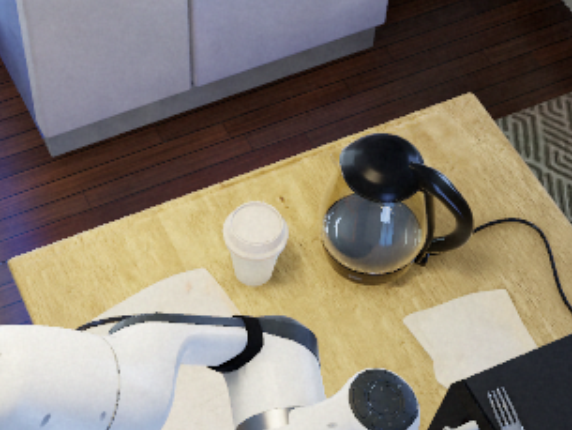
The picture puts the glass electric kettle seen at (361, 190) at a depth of 1.77 m.
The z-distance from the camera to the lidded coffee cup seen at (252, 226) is 1.83 m.
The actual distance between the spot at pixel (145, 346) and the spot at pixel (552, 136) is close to 2.28 m.
